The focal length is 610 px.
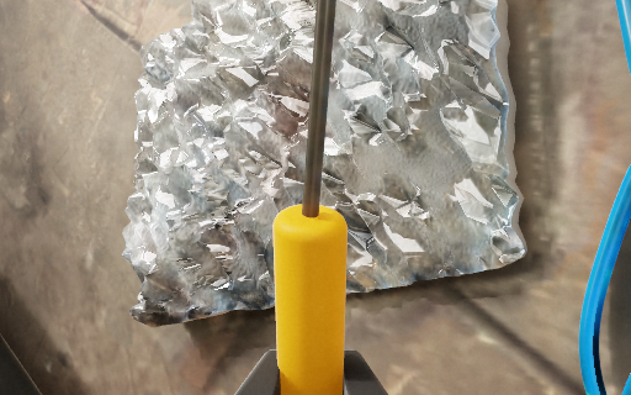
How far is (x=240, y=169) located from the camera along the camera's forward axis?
39.9 cm

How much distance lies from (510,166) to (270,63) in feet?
0.530

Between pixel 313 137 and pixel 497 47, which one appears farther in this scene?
pixel 497 47

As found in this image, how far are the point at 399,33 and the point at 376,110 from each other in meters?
0.044

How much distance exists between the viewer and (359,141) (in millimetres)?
354

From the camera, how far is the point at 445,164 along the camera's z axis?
336 millimetres

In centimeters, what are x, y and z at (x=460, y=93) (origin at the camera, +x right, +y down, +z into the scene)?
(7.8, -5.6, 32.8)

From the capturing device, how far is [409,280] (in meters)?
0.359

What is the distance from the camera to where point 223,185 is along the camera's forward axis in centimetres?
40.5

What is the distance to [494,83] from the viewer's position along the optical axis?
12.90 inches

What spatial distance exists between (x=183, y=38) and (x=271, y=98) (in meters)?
0.117

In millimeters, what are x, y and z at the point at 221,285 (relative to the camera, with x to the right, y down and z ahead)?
(-65, 61, 417)

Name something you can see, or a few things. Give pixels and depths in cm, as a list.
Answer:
- blue hose [613, 228]: 30.1 cm
- yellow handled awl [321, 340]: 9.6 cm

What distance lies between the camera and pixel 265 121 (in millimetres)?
385

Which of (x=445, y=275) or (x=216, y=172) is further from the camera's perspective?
(x=216, y=172)

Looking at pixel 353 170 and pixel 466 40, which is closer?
pixel 466 40

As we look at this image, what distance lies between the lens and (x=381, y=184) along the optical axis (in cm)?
35.1
